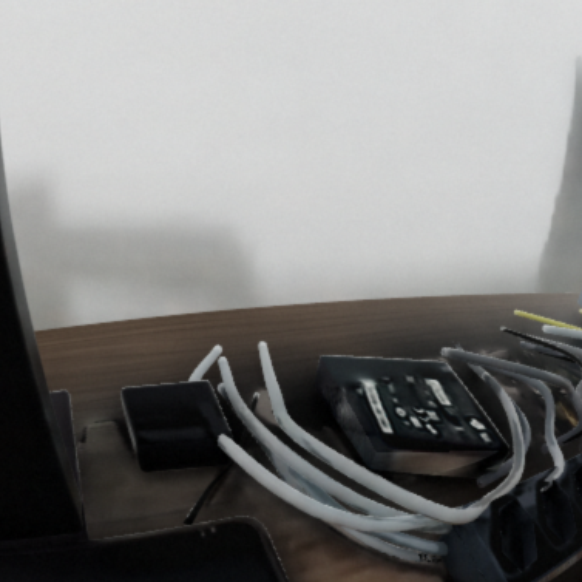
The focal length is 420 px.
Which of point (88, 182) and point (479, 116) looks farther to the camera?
point (479, 116)

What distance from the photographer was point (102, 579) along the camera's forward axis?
111 millimetres

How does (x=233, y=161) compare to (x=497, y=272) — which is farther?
(x=497, y=272)

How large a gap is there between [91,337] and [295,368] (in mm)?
149

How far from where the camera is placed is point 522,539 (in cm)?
14.4

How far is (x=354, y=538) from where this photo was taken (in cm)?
16.0

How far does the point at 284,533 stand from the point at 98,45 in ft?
1.093

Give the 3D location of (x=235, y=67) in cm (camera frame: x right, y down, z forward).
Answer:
(-3.4, -18.0, 30.0)

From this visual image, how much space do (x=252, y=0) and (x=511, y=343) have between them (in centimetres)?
36.2

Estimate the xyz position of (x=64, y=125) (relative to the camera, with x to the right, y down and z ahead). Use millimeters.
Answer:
(-160, -132, 265)

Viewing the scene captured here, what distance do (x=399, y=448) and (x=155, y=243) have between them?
24.8cm

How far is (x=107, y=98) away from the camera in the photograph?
0.889 feet

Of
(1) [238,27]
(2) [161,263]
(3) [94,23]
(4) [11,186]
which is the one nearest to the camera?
(3) [94,23]

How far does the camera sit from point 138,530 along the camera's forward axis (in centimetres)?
14.6

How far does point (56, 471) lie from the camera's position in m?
0.113

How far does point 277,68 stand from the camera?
31.3cm

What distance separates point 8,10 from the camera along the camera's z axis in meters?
0.209
